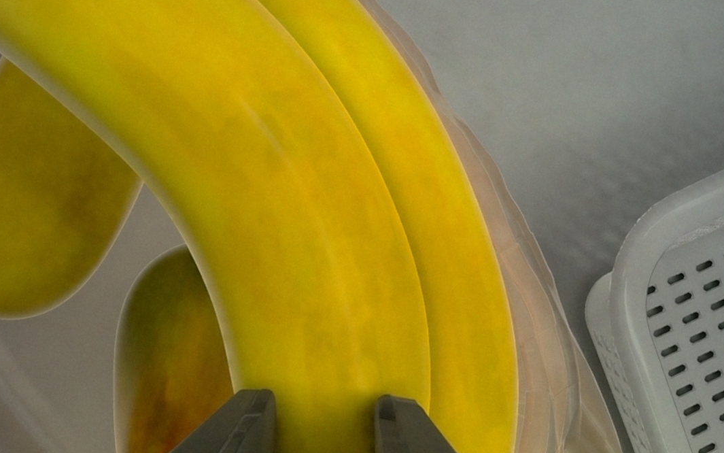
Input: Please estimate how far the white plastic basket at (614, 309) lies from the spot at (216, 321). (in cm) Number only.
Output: 13.4
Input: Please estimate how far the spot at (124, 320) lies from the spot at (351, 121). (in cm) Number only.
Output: 18.5
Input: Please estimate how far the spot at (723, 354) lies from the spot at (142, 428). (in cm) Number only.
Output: 26.4
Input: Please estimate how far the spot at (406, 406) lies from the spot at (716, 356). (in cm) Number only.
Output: 31.5
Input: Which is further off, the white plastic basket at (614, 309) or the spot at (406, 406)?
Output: white plastic basket at (614, 309)
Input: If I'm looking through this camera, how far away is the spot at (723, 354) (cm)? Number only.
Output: 40.7
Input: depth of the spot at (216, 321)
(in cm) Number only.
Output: 30.5
